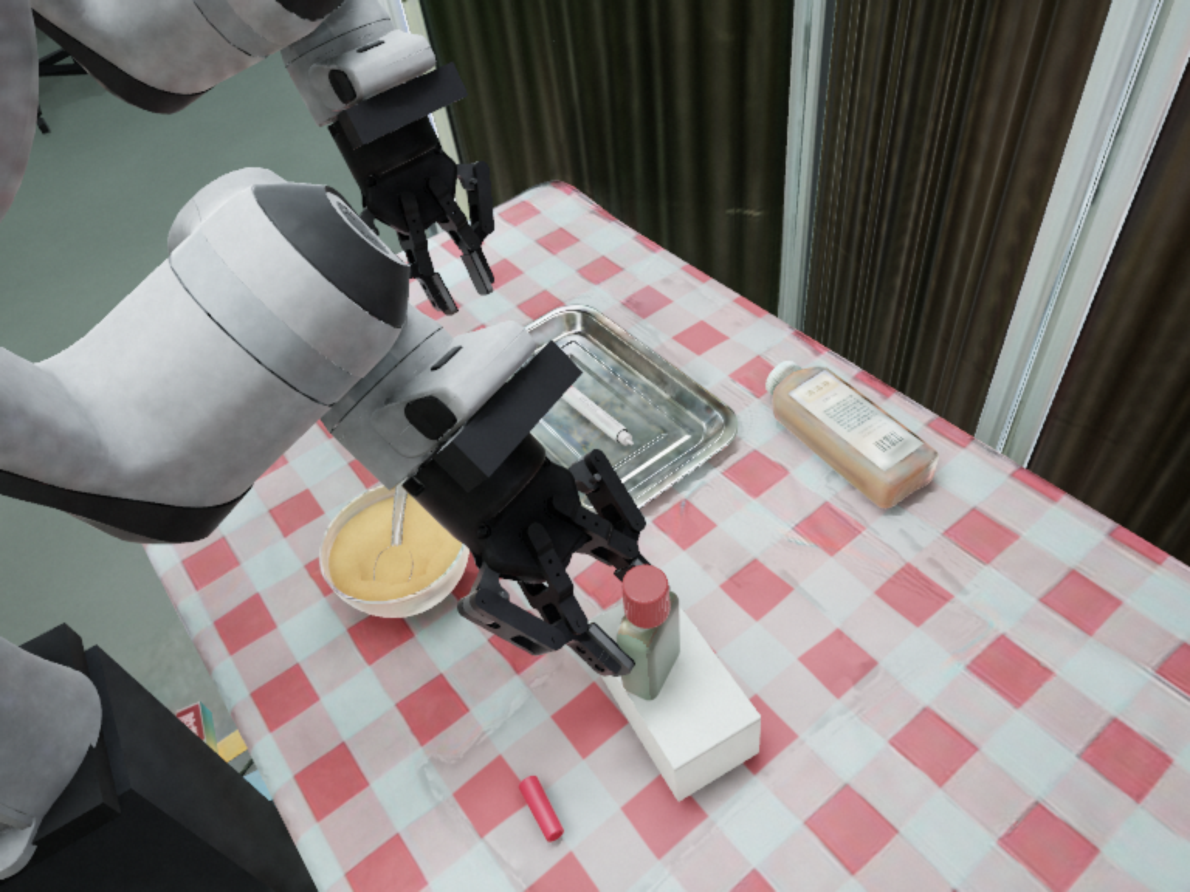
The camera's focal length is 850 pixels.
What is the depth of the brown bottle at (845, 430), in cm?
71.2
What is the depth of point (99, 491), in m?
0.34
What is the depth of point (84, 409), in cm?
34.0
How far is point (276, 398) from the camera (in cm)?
36.6
